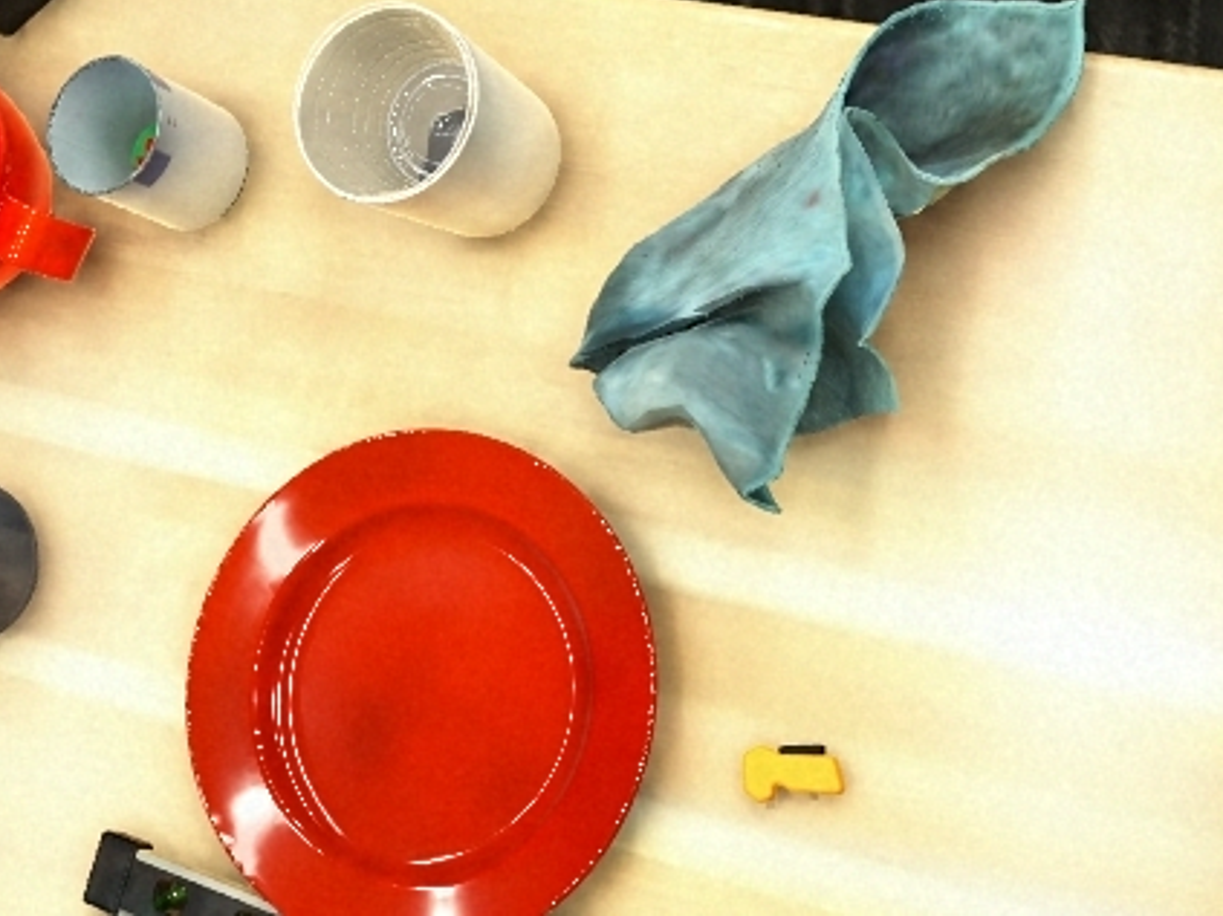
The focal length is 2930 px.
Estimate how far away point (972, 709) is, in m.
1.33
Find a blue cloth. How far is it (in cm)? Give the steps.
Location: (756, 267)
Endpoints: (650, 430), (1083, 46)
Apparent span = √((1083 - 650)² + (430 - 46)²) = 579 px
Physical span ≈ 27.0 cm
Distance from the camera = focal length · physical span / apparent span = 2930 · 27.0 / 579 = 136.6 cm
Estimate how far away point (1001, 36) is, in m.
1.38
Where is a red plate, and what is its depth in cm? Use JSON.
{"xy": [374, 663], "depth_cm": 147.0}
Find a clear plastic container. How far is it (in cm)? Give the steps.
Location: (388, 67)
Endpoints: (383, 0), (383, 198)
Apparent span = 198 - 0 = 198 px
Physical span ≈ 9.5 cm
Distance from the camera = focal length · physical span / apparent span = 2930 · 9.5 / 198 = 140.6 cm
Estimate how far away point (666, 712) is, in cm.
140.0
